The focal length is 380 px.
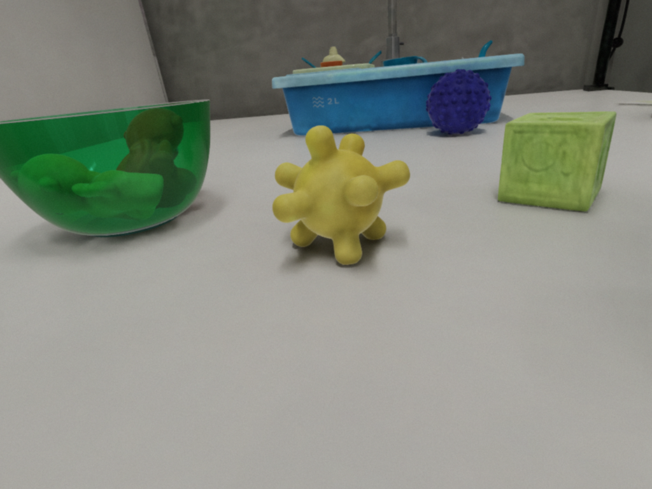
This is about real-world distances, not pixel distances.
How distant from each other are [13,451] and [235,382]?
65 mm

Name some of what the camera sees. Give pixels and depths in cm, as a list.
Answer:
- purple blue ball [459, 111]: 49.7 cm
- yellow green block [545, 157]: 23.7 cm
- blue toy sink [344, 74]: 58.9 cm
- green bowl [104, 155]: 21.7 cm
- yellow spiky toy [328, 189]: 18.5 cm

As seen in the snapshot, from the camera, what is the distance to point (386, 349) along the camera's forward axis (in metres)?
0.136

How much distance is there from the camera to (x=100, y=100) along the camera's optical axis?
866 millimetres

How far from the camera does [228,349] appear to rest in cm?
14.4

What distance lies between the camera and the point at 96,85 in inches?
33.66

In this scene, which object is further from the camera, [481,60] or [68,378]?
[481,60]

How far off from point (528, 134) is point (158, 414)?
250 mm

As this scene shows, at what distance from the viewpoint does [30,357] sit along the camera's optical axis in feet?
0.493

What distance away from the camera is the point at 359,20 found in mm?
1030

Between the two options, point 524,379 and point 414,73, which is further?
point 414,73

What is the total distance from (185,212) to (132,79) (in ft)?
2.855

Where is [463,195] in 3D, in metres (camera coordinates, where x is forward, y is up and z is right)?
(0.286, 0.037, 0.105)

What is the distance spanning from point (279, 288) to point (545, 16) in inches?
45.54

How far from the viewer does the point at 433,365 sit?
0.414 ft

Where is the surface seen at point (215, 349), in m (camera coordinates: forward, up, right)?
(0.145, -0.040, -0.042)

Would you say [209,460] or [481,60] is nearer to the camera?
[209,460]

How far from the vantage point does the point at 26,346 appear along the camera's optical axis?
0.158 m
